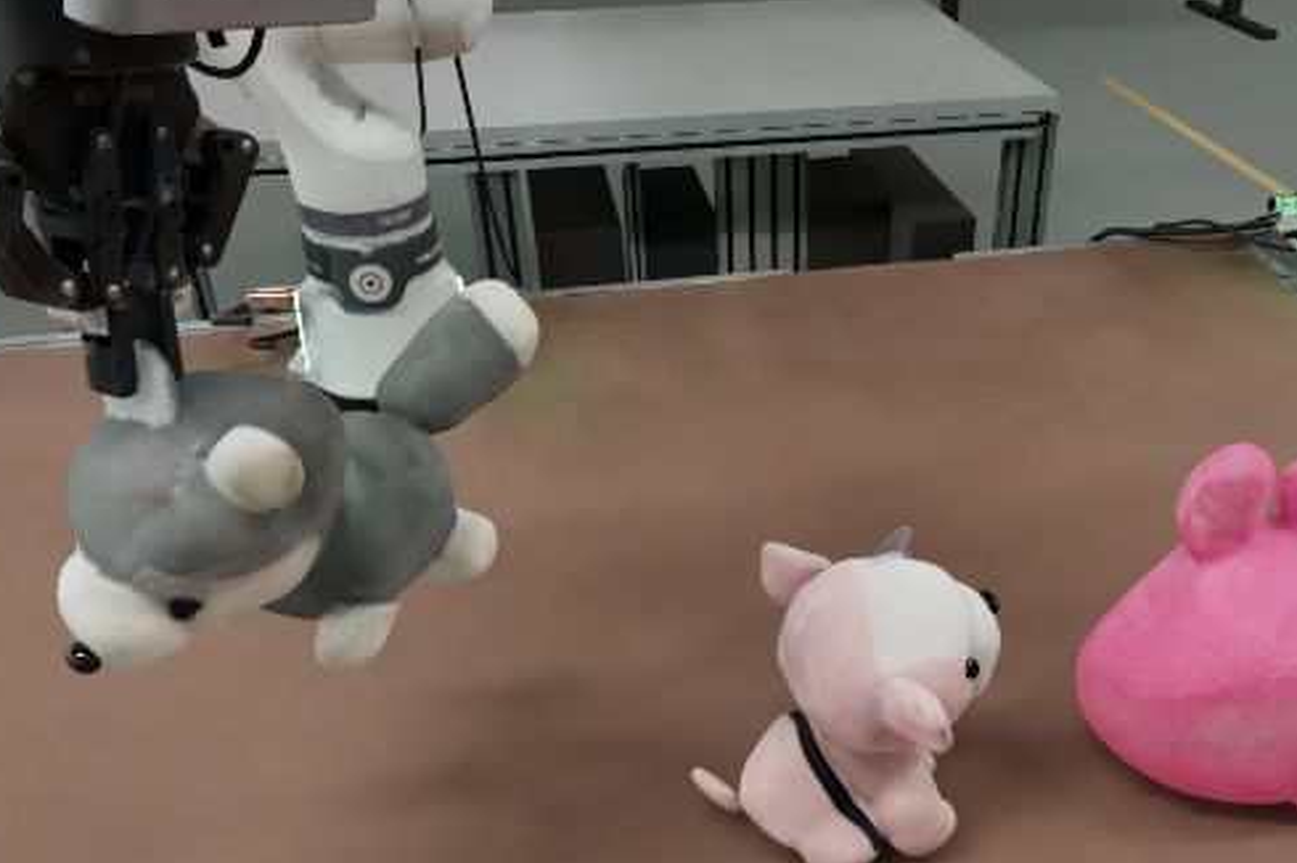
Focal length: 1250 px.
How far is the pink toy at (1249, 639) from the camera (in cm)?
70.9
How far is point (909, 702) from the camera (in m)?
0.608
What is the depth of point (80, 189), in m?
0.455
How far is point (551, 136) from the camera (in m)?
1.902
